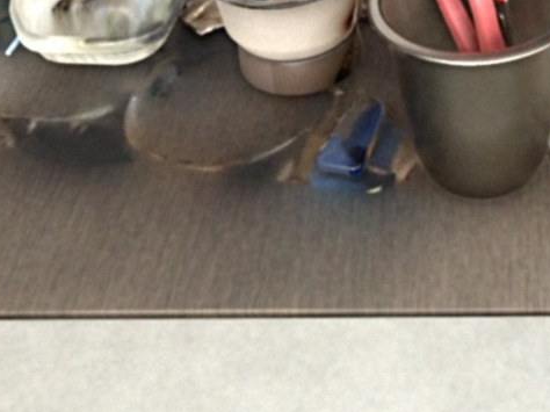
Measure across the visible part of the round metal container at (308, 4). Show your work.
Real size ≈ 11.7 cm
Edge pixels: (216, 4), (362, 4)
Size in pixels = 362 − 216 = 146 px
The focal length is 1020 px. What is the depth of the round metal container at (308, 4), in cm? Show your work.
Distance = focal length × real size / size in pixels = 1020 × 11.7 / 146 = 81.7 cm
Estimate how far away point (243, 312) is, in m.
0.680
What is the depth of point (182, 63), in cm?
89.9
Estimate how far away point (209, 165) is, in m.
0.792
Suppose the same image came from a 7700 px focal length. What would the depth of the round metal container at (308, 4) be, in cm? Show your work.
Distance = focal length × real size / size in pixels = 7700 × 11.7 / 146 = 617.1 cm
